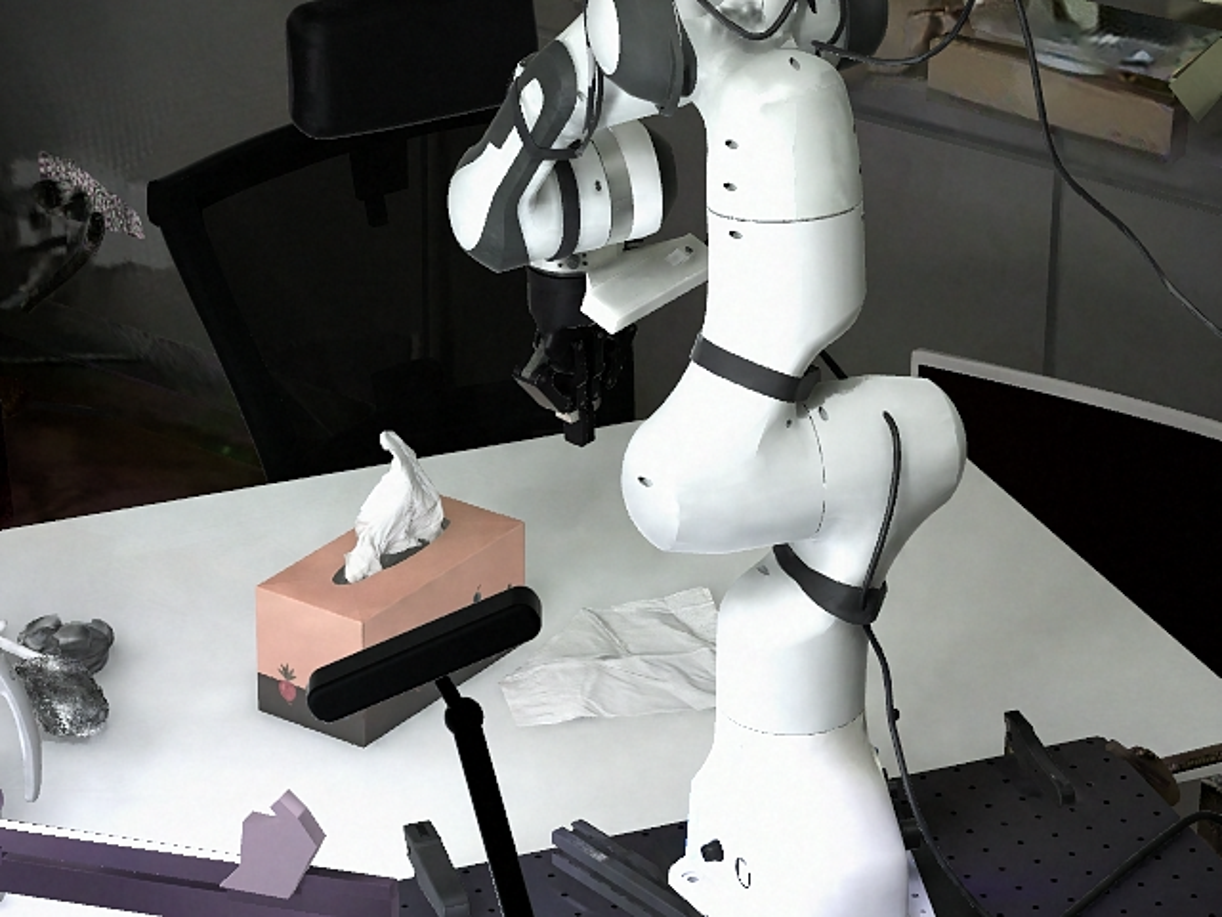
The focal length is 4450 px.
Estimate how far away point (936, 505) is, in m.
3.207
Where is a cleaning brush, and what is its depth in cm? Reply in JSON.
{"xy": [60, 713], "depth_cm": 375.3}
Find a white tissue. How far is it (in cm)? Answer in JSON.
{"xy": [585, 667], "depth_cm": 389.1}
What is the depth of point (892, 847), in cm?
323.3
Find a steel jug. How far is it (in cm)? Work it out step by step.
Position in the image: (14, 682)
Edges: (6, 657), (39, 794)
Size in the image = √((39 - 6)² + (794 - 657)²) = 141 px
True size ≈ 11.7 cm
Distance = focal length × true size / size in the image = 4450 × 11.7 / 141 = 369.3 cm
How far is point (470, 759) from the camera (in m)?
3.042
